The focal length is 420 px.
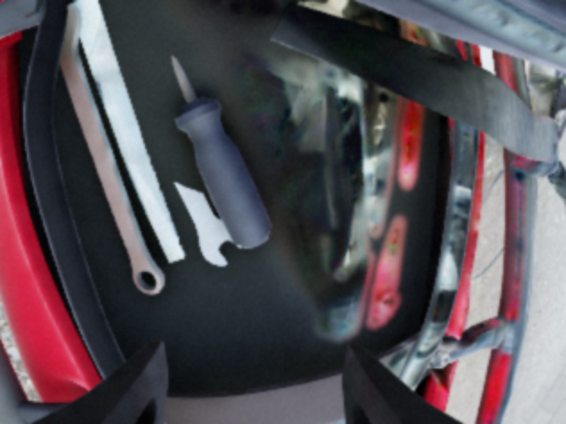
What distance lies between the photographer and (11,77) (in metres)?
0.166

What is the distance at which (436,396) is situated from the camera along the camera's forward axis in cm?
20.8

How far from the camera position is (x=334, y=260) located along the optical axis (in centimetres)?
22.3

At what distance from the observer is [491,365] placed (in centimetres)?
22.5

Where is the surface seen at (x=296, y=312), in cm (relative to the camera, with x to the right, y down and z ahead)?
(0.8, 5.5, 22.3)

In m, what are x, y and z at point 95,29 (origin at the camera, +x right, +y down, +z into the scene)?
(-0.084, -0.081, 0.161)

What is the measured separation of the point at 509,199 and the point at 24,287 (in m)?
0.256

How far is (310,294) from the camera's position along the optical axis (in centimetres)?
22.3

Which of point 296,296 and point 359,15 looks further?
point 296,296

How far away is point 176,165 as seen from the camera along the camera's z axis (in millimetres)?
186

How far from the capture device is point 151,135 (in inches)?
7.09

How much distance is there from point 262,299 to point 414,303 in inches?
3.77

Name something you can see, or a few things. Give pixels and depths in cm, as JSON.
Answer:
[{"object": "dark screwdriver", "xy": [239, 201], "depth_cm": 18.0}, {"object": "dark grey strap", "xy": [369, 45], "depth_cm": 14.0}, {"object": "silver bar", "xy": [97, 59], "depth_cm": 16.5}, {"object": "silver open end wrench", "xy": [208, 228], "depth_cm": 19.7}]

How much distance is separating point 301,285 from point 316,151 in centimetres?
7.2

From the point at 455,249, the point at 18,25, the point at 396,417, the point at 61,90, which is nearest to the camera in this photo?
the point at 396,417

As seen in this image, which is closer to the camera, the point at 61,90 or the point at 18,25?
the point at 18,25

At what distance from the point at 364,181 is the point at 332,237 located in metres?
0.034

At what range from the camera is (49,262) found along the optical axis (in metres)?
0.240
